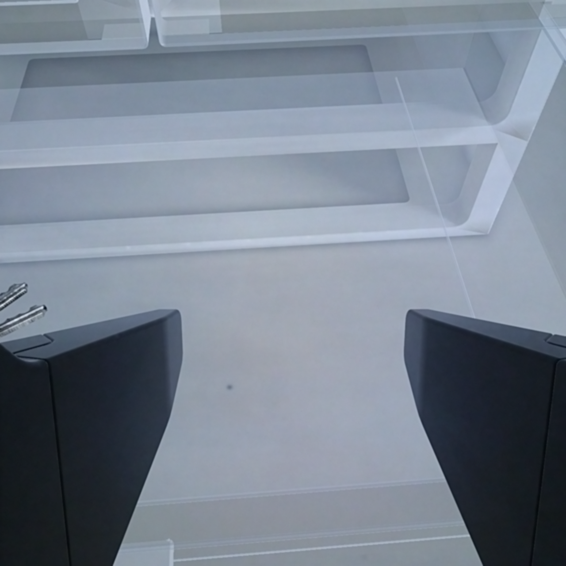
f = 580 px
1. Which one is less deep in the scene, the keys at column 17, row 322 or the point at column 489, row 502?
point at column 489, row 502
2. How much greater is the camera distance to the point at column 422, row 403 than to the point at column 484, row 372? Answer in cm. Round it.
2
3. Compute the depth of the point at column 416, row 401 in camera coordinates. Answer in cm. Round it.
10
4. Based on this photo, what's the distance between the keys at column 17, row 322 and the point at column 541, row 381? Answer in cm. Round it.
19
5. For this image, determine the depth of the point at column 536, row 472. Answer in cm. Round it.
6
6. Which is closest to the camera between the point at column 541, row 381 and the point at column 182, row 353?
point at column 541, row 381
